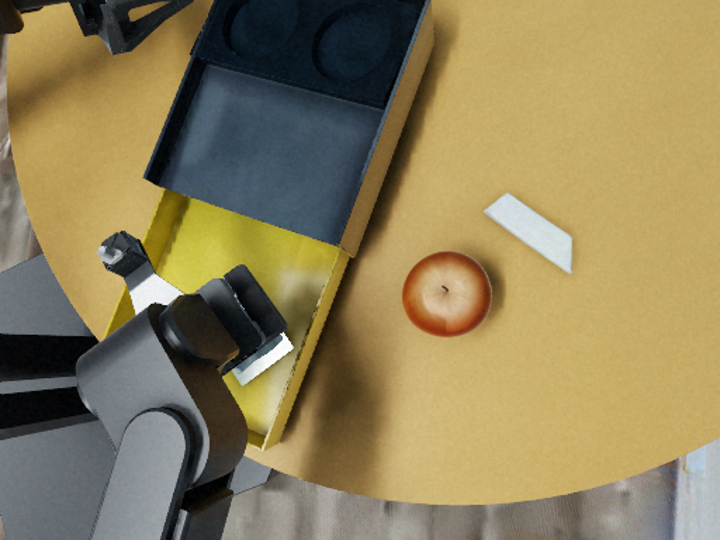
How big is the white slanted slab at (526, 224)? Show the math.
Real size ≈ 9.0 cm
Endpoints: (494, 202), (572, 256)
Size in the image = √((572 − 494)² + (256 − 202)²) = 95 px
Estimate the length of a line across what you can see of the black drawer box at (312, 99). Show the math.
Real size ≈ 21.8 cm
Endpoints: (189, 54), (400, 132)
Size in the image = √((400 − 189)² + (132 − 54)²) = 225 px
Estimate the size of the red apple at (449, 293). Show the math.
Real size ≈ 7.9 cm
Endpoints: (402, 293), (491, 293)
Size in the image = 491 − 402 = 89 px
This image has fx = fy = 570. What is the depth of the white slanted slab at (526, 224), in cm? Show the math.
Distance from the camera = focal length × real size ÷ size in the image = 570 × 9.0 ÷ 95 = 54.0 cm
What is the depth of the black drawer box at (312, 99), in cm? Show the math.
Distance from the camera = focal length × real size ÷ size in the image = 570 × 21.8 ÷ 225 = 55.2 cm
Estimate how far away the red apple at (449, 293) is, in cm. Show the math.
Distance from the camera = focal length × real size ÷ size in the image = 570 × 7.9 ÷ 89 = 50.6 cm
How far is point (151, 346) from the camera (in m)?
0.340
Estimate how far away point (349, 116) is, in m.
0.542
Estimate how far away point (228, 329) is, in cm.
44.9
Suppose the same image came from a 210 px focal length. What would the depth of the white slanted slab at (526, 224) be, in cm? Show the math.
Distance from the camera = focal length × real size ÷ size in the image = 210 × 9.0 ÷ 95 = 19.9 cm
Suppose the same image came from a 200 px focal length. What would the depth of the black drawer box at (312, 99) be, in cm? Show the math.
Distance from the camera = focal length × real size ÷ size in the image = 200 × 21.8 ÷ 225 = 19.4 cm
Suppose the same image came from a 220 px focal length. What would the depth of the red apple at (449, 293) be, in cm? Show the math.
Distance from the camera = focal length × real size ÷ size in the image = 220 × 7.9 ÷ 89 = 19.5 cm
